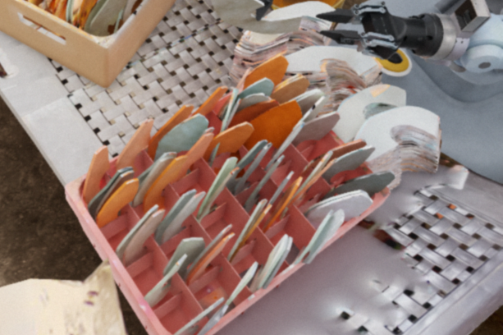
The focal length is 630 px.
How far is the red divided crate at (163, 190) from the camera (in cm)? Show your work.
Physical size: about 30.2 cm
Opposite edges: (175, 113), (287, 277)
Size in pixels = sqrt((287 - 175)^2 + (277 - 113)^2) = 199 px
Distance from the camera = focal length * physical size / size in pixels = 630 * 30.2 / 199 = 95.6 cm
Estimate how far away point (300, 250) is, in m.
1.030
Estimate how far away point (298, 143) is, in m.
1.080
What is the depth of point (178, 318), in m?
0.982
